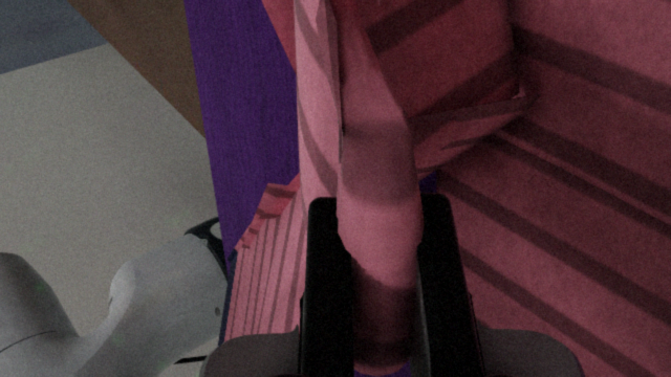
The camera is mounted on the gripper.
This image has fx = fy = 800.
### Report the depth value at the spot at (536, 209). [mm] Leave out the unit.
237

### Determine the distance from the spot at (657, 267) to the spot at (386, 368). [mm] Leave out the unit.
114

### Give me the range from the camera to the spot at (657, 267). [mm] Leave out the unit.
206

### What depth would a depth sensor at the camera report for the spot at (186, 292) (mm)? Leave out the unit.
765

